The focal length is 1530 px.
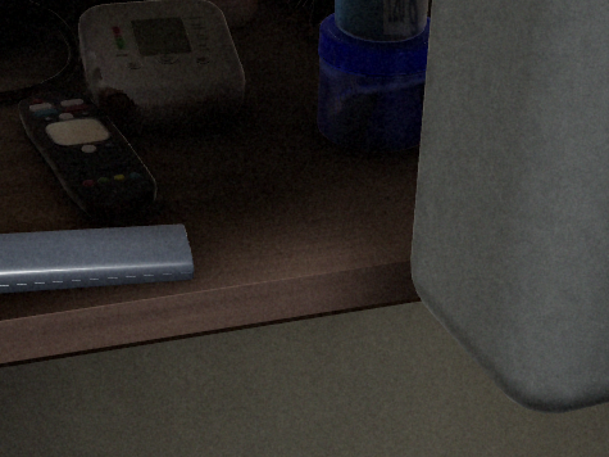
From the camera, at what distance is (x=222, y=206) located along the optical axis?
862mm

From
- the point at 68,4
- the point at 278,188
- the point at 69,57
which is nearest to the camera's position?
the point at 278,188

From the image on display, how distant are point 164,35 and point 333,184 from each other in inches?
6.62

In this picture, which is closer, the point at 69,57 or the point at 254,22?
the point at 69,57

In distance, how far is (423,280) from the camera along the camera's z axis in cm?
50.0

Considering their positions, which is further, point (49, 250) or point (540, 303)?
point (49, 250)

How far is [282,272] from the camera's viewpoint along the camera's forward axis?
801 mm

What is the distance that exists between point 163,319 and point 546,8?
41.5 centimetres

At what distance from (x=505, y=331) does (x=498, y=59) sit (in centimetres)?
8.2

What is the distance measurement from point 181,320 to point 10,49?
33.9 cm

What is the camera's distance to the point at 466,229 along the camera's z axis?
0.466 m

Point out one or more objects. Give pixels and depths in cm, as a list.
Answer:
- black remote control (86, 157): 87.9 cm
- dark looping cord (27, 7): 103.9 cm
- white blood pressure monitor (136, 59): 95.1 cm
- blue jar (373, 114): 91.3 cm
- small jar (358, 1): 89.0 cm

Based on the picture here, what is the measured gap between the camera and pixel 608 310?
444mm

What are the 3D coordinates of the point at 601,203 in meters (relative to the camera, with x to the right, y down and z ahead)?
(0.083, -0.007, 0.424)

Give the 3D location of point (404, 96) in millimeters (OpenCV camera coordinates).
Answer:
(60, -78, 911)

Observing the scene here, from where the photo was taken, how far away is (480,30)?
1.436 feet

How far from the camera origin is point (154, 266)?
0.783 meters

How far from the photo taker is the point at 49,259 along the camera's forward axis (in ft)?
2.545
